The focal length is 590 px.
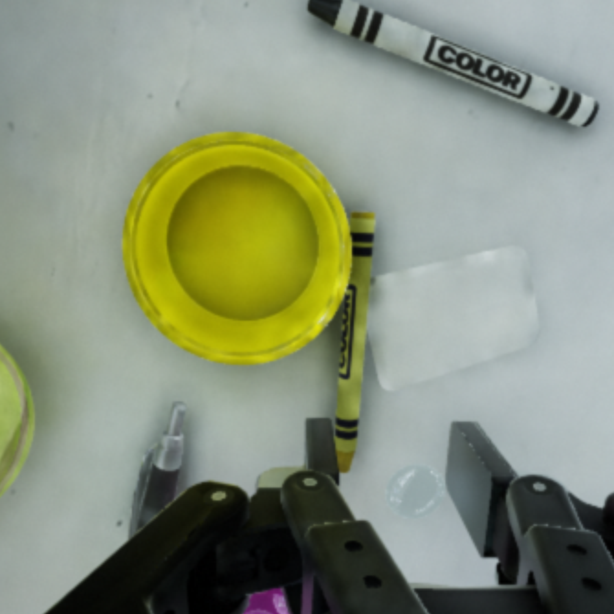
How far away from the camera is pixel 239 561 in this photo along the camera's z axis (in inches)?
4.42

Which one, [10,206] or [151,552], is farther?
[10,206]

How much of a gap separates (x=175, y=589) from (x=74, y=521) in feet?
0.421

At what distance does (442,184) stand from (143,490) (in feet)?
0.469

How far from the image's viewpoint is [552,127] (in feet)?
0.611

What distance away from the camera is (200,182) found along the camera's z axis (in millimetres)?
177

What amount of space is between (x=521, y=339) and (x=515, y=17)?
9.6 centimetres

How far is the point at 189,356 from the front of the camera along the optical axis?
19.3cm

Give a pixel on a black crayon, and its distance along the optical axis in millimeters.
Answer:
(569,103), 177 millimeters

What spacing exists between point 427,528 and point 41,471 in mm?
141

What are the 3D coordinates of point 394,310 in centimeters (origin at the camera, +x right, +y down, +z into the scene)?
(2.9, 0.2, 19.2)

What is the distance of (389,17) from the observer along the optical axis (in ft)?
0.563

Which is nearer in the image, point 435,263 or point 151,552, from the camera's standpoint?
point 151,552

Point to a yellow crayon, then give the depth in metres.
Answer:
[361,220], 0.180 metres

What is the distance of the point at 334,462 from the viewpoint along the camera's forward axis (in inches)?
5.36

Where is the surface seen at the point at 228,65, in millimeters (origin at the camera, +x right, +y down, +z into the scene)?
(-23, -68, 178)

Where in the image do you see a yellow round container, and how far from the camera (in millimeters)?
[252,296], 185 millimeters

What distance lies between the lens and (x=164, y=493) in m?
0.190

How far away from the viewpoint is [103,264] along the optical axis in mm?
186
